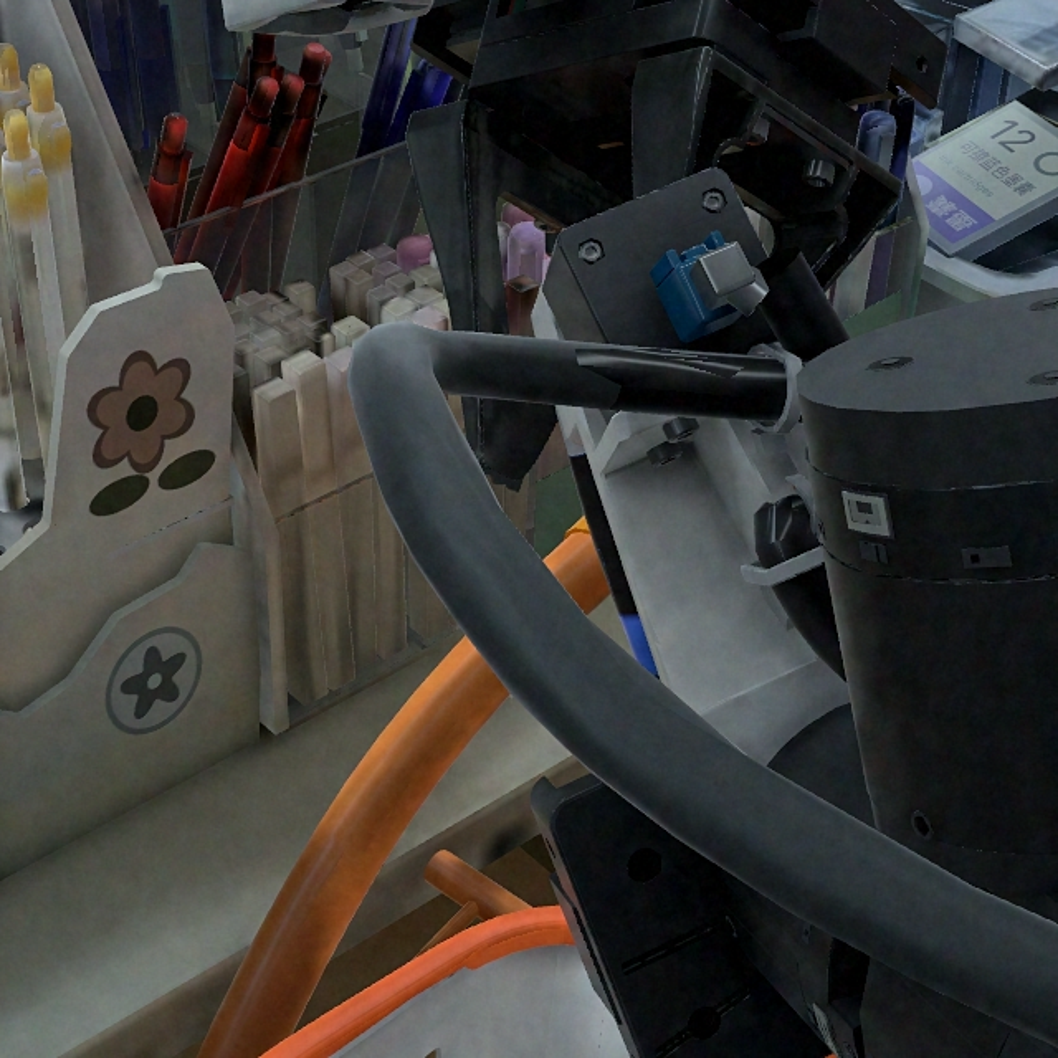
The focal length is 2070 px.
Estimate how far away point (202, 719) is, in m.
0.669
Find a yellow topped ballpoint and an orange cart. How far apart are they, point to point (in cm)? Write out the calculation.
Yellow topped ballpoint: at (38, 260), depth ≈ 59.6 cm
Orange cart: at (262, 1024), depth ≈ 58.5 cm
Difference across the image ≈ 22.7 cm
Depth difference = 59.6 - 58.5 = 1.1 cm
Straight-line distance = √(difference across the image² + depth difference²) = √(22.7² + 1.1²) = 22.7 cm
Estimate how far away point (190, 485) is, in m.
0.626
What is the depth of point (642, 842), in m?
0.334
